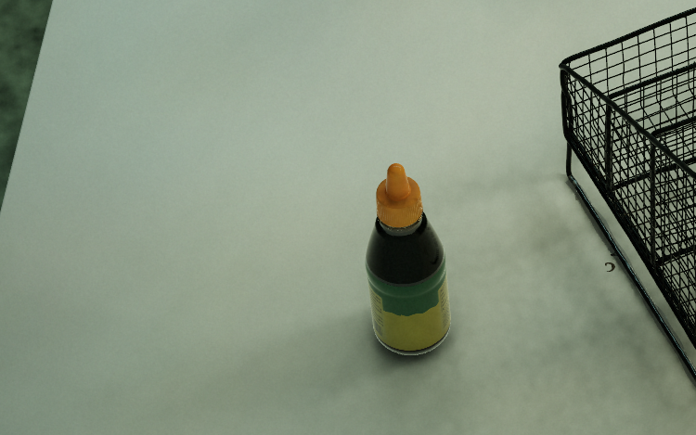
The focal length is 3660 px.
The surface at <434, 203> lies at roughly 2.66 m from the camera.
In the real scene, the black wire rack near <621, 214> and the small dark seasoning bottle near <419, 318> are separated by 0.17 m, point to point.
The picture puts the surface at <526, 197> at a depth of 2.66 m.
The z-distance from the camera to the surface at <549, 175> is 2.67 m.
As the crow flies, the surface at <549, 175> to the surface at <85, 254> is 0.34 m.
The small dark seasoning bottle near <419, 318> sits 2.54 m from the camera.
